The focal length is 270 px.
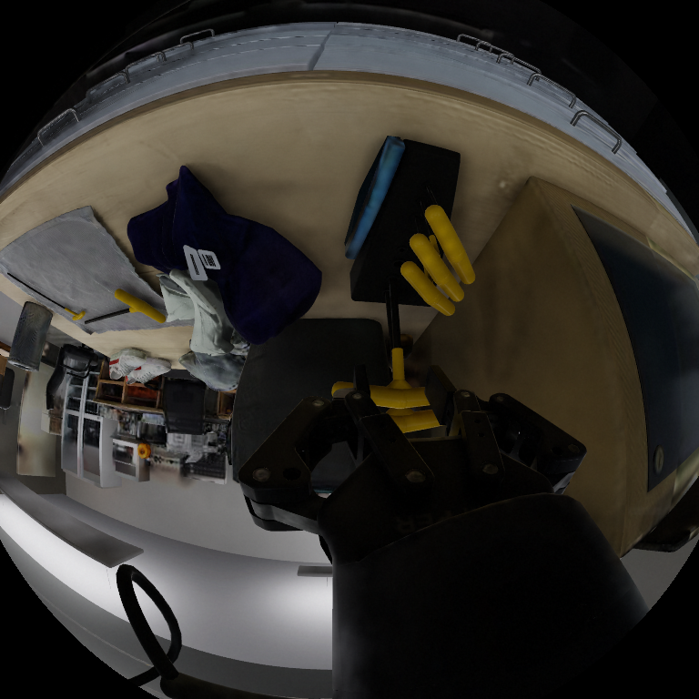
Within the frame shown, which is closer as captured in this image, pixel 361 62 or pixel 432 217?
pixel 432 217

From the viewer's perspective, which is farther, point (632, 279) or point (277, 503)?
point (632, 279)

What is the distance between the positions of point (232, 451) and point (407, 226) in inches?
17.30

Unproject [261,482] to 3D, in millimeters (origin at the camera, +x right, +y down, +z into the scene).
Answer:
(-27, 41, 75)

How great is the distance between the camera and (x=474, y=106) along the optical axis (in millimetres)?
134

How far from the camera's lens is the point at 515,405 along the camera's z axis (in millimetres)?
116

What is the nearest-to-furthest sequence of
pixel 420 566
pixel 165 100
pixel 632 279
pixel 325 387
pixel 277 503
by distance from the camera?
pixel 420 566 → pixel 277 503 → pixel 165 100 → pixel 632 279 → pixel 325 387

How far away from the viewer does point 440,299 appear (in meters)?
0.190

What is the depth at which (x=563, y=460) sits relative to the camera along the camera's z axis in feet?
0.255

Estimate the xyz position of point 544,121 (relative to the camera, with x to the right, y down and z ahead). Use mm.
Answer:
(200, -233, 158)

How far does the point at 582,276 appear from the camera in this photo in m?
0.145

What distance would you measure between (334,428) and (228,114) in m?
0.234

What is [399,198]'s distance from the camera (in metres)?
0.212

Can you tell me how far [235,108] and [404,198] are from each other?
0.161 metres

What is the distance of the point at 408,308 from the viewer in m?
0.459

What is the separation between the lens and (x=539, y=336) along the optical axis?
202 millimetres

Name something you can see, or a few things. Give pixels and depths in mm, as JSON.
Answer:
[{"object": "large hex key", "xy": [408, 399], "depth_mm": 247}, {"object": "dark blue cloth", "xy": [266, 283], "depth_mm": 272}, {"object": "white cloth", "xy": [209, 314], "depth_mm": 255}]

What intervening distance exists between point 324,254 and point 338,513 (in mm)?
304
